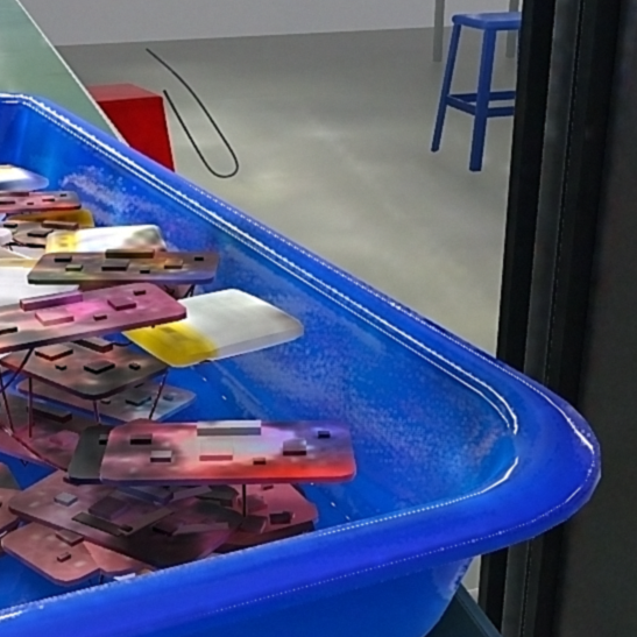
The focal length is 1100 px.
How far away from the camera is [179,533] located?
151 millimetres

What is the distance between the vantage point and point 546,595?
791mm

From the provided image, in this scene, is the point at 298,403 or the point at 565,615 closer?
the point at 298,403

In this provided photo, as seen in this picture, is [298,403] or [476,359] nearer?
[476,359]

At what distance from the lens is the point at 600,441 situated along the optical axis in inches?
29.48

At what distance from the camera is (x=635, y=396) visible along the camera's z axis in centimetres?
74.6

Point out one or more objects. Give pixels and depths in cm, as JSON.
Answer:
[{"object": "red board", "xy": [280, 455], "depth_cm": 14.5}]

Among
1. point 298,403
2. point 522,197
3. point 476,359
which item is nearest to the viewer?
point 476,359

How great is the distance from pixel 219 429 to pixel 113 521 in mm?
21

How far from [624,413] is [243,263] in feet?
1.903

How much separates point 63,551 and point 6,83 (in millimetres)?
524

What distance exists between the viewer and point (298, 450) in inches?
5.72

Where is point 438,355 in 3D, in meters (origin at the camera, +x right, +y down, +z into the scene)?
(0.017, 0.005, 0.161)

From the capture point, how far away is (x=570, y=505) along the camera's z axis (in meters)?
0.123

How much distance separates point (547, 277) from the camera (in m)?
0.744

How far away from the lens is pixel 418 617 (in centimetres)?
13.4

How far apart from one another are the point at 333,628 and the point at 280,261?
92mm

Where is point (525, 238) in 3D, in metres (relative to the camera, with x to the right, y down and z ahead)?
(0.140, -0.054, 0.767)
